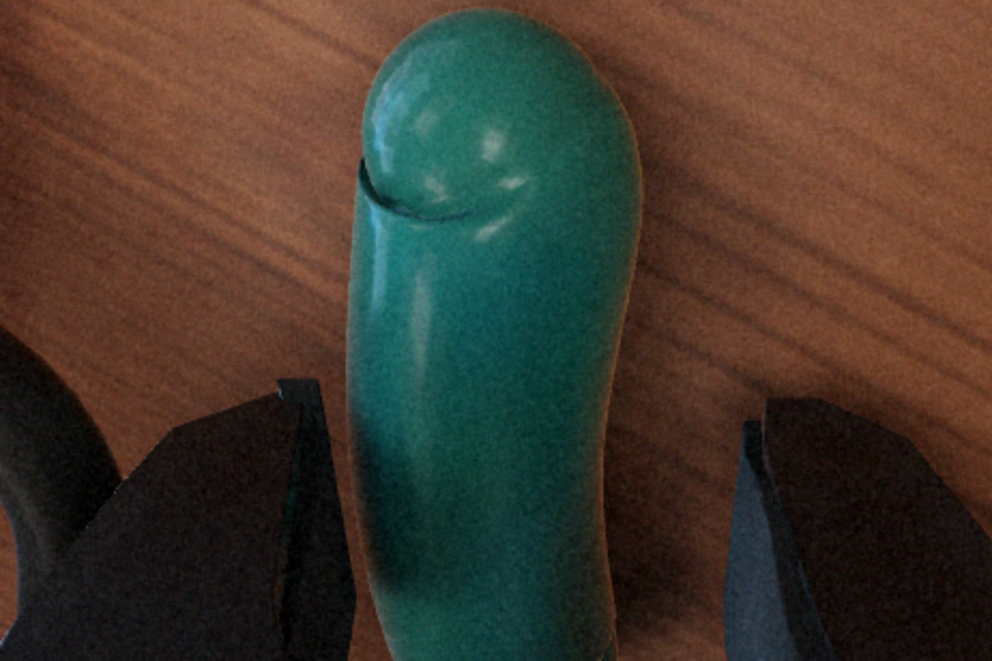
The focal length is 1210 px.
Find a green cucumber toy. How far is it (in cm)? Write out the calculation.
Position in the image: (527, 642)
Opposite edges: (346, 378), (611, 392)
Size in the image = √((611 − 346)² + (392 − 378)²) = 265 px
Real size ≈ 2.1 cm
Depth = focal length × real size ÷ size in the image = 1210 × 2.1 ÷ 265 = 9.6 cm
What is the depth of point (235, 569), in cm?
7.5
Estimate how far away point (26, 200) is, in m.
0.129
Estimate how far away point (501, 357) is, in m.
0.085
